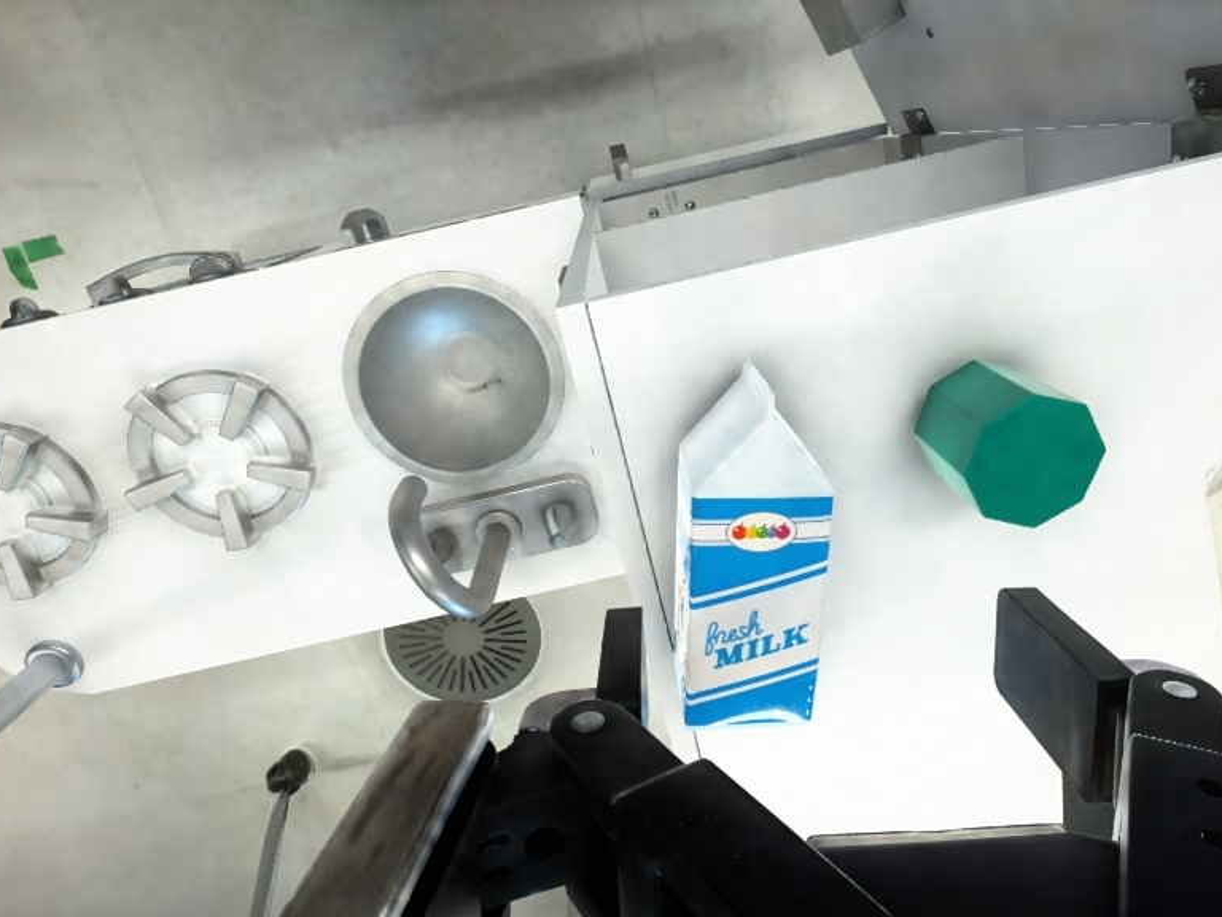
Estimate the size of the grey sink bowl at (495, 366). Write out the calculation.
Physical size ≈ 16.4 cm
Opposite edges: (374, 297), (532, 455)
Apparent size = √((532 - 374)² + (455 - 297)²) = 223 px
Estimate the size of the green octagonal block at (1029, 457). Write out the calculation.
Physical size ≈ 5.2 cm
Opposite edges: (922, 404), (1088, 487)
Apparent size = √((1088 - 922)² + (487 - 404)²) = 186 px
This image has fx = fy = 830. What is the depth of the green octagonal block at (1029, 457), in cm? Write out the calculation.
Depth = focal length · physical size / apparent size = 830 · 5.2 / 186 = 23.2 cm
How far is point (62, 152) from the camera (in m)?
0.956
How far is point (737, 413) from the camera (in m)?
0.233
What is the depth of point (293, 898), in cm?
7.9
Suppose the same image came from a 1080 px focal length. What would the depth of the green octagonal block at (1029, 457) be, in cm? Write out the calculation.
Depth = focal length · physical size / apparent size = 1080 · 5.2 / 186 = 30.2 cm
